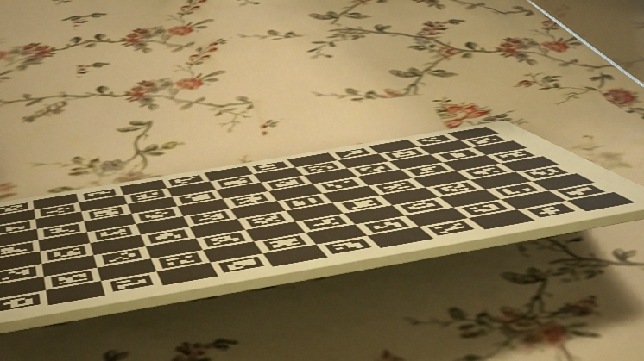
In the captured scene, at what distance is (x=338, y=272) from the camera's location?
542 millimetres

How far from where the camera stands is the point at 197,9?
0.919 m

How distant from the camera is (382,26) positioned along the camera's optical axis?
2.888 ft

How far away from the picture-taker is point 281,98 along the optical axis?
2.639 ft

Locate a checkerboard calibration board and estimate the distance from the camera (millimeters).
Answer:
(406, 199), 623 millimeters

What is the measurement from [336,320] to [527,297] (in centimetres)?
7.7

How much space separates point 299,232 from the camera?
0.591 m

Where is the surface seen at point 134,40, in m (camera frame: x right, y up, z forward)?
(-0.108, 0.081, 0.886)

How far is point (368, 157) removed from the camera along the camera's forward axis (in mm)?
709

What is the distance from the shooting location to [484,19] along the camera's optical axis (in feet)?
2.891

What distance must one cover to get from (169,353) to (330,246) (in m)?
0.085

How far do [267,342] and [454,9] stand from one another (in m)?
0.348

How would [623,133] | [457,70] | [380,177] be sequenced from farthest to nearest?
1. [457,70]
2. [623,133]
3. [380,177]

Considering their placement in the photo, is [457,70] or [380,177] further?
[457,70]

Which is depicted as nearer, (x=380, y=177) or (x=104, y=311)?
(x=104, y=311)

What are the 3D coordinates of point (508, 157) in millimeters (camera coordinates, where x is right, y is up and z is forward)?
(82, 10, 675)

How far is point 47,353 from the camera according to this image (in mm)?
611
